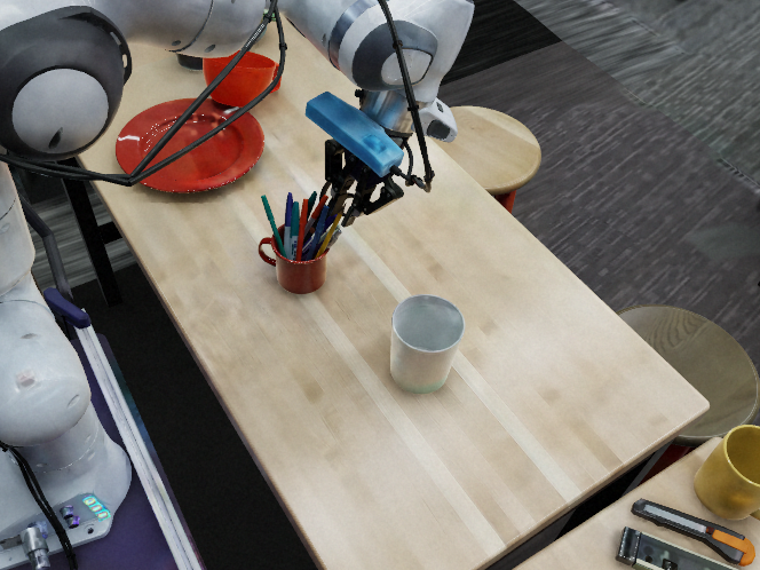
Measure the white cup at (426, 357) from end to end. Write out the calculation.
Physical size ≈ 14.2 cm
Opposite edges: (425, 393), (429, 294)
Size in the image = sqrt((429 - 425)^2 + (393 - 294)^2) = 99 px
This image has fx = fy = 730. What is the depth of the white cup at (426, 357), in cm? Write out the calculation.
Depth = focal length * physical size / size in the image = 730 * 14.2 / 99 = 104.7 cm
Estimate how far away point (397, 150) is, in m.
0.862
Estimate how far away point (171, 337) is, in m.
2.274
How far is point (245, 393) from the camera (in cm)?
102.1
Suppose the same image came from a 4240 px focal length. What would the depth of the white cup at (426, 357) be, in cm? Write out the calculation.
Depth = focal length * physical size / size in the image = 4240 * 14.2 / 99 = 608.2 cm
